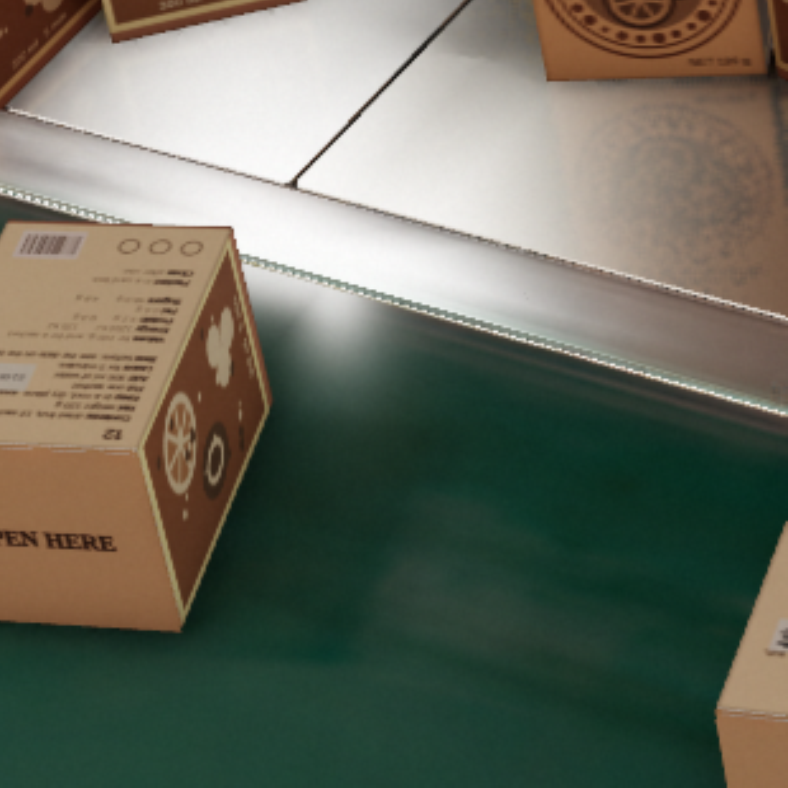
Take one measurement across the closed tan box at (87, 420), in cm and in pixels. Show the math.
Physical size ≈ 12.4 cm
Opposite edges: (74, 625), (100, 223)
Apparent size = sqrt((100 - 74)^2 + (625 - 223)^2) = 403 px
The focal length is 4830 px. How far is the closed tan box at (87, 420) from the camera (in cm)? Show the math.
Distance = focal length * physical size / apparent size = 4830 * 12.4 / 403 = 148.6 cm
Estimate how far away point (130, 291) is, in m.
1.442
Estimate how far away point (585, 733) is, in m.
1.355
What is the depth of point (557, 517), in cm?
142.9
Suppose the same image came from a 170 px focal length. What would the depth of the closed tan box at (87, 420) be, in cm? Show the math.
Distance = focal length * physical size / apparent size = 170 * 12.4 / 403 = 5.2 cm
